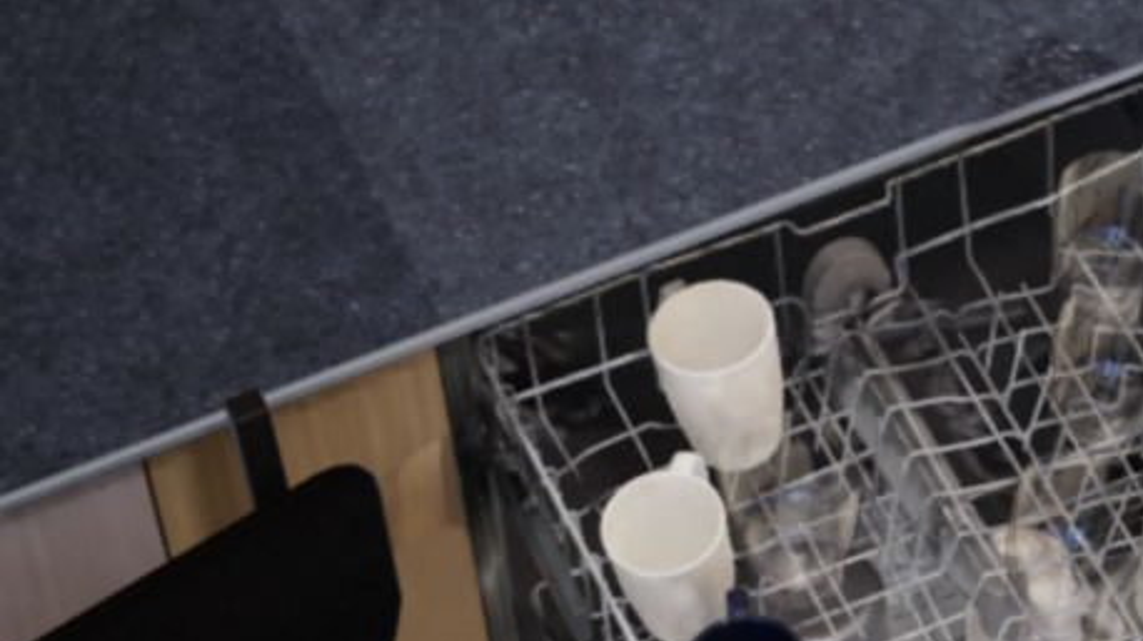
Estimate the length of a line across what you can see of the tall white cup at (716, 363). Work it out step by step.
True span ≈ 8.4 cm
Edge pixels: (661, 384), (778, 342)
Span in pixels = √((778 - 661)² + (384 - 342)²) = 124 px
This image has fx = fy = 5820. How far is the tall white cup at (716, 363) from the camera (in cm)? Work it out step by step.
Depth = focal length × true span / span in pixels = 5820 × 8.4 / 124 = 394.3 cm
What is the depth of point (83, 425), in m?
3.701
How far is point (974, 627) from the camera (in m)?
4.188
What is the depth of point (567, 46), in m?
3.880
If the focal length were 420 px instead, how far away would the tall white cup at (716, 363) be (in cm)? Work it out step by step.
Depth = focal length × true span / span in pixels = 420 × 8.4 / 124 = 28.5 cm
